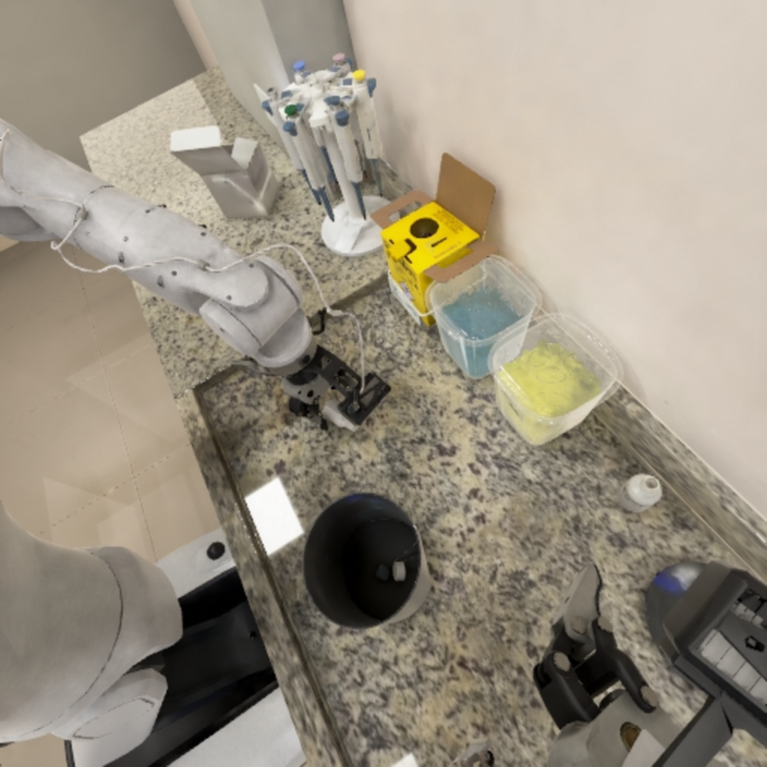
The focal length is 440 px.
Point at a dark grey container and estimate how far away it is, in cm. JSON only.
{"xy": [351, 540], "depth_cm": 64.0}
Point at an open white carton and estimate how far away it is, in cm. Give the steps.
Location: (205, 156)
Edges: (197, 127), (269, 210)
Apparent size = √((269 - 197)² + (210 - 127)²) = 110 px
Actual size ≈ 20.9 cm
Depth = focal length × actual size / apparent size = 440 × 20.9 / 110 = 83.6 cm
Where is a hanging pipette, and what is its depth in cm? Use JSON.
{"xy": [298, 131], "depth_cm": 65.6}
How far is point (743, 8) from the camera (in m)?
0.272
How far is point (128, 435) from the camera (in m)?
1.865
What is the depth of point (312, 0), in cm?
68.6
